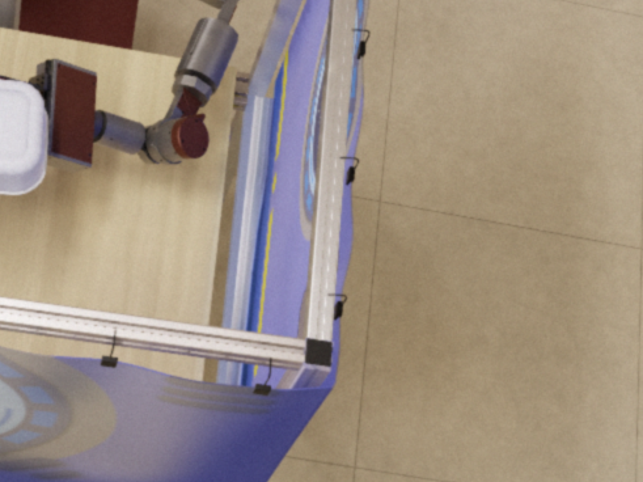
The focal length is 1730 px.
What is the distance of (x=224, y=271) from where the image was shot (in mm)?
3624

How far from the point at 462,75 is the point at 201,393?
2045 millimetres

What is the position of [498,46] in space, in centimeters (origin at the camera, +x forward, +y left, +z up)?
(397.9, -40.6, 44.7)

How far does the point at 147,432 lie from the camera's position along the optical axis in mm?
2190

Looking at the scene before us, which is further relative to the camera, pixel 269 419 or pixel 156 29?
pixel 156 29

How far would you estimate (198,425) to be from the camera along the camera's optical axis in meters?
2.131

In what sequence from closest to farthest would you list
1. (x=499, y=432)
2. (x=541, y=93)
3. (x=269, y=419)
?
(x=269, y=419)
(x=499, y=432)
(x=541, y=93)

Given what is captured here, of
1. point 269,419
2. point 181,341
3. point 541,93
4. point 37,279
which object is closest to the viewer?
point 181,341

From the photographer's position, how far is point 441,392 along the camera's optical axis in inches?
142.60

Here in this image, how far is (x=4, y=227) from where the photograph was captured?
2.759 metres

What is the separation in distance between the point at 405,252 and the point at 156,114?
3.221 ft

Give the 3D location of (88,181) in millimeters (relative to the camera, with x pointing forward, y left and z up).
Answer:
(2820, 380, 97)

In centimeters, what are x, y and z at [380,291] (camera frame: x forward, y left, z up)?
(368.1, -12.5, -10.7)

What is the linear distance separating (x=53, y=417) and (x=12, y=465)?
258 mm

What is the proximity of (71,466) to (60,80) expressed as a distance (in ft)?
1.941

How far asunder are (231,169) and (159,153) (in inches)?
23.18

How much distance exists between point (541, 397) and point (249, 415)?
167.8 centimetres

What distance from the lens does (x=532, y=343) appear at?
370.8 centimetres

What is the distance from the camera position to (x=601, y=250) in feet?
12.566

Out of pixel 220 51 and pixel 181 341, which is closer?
pixel 181 341

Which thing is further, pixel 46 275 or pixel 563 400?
pixel 563 400

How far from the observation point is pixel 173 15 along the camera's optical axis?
12.576 ft

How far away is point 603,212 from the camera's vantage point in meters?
3.868
